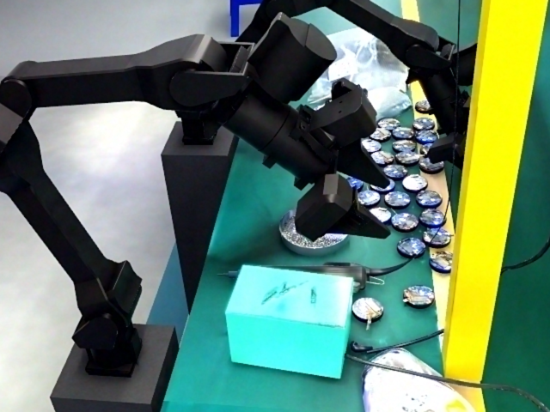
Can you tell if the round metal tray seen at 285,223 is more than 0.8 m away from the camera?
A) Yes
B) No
A)
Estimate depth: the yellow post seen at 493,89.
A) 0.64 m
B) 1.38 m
A)
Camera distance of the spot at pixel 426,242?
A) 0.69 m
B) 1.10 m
B)
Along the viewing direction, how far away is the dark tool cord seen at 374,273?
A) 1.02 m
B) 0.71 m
A)
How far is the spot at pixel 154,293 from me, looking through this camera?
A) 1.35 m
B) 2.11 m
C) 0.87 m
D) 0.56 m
B)
